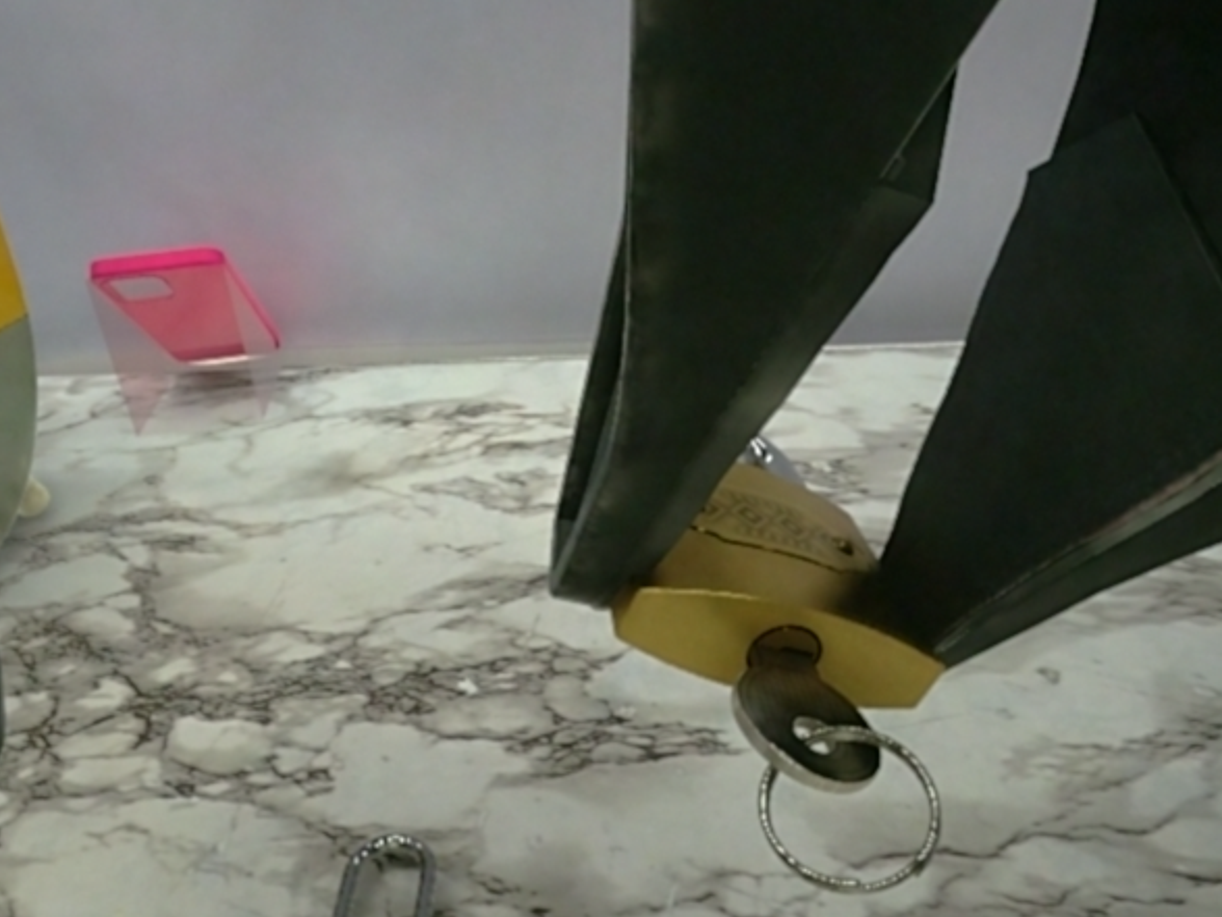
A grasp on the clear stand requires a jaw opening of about 10.1 centimeters.
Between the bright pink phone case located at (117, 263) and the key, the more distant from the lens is the bright pink phone case.
